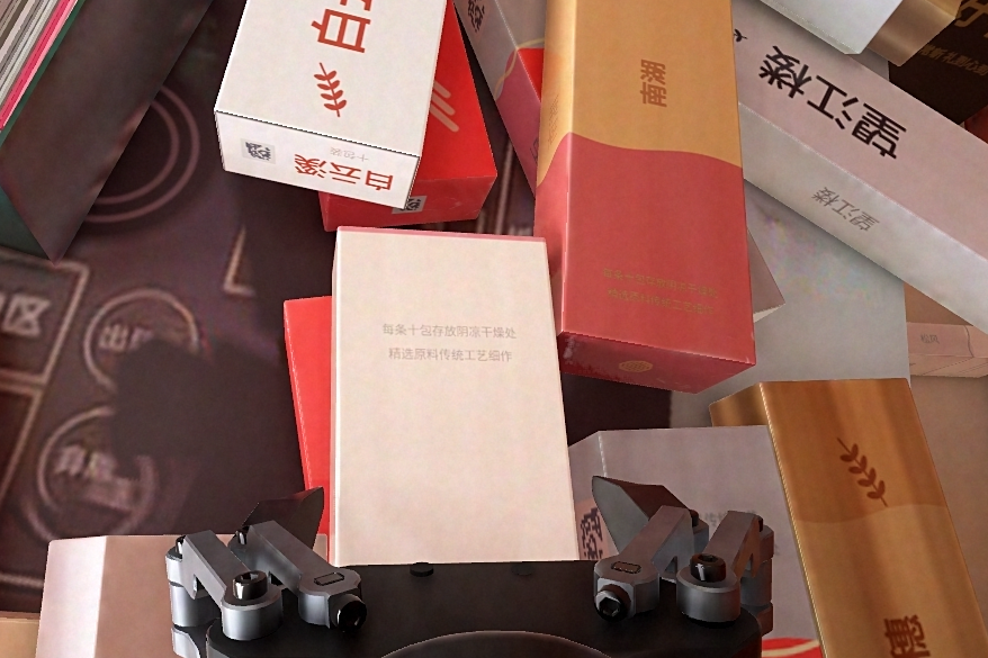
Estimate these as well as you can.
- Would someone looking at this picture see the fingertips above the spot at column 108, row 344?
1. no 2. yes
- 1
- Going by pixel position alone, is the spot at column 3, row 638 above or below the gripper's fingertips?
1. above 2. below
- 2
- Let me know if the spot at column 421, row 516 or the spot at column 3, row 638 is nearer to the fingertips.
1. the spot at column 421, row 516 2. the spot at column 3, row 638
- 1
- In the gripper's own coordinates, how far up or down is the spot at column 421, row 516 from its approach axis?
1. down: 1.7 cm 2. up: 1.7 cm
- 1
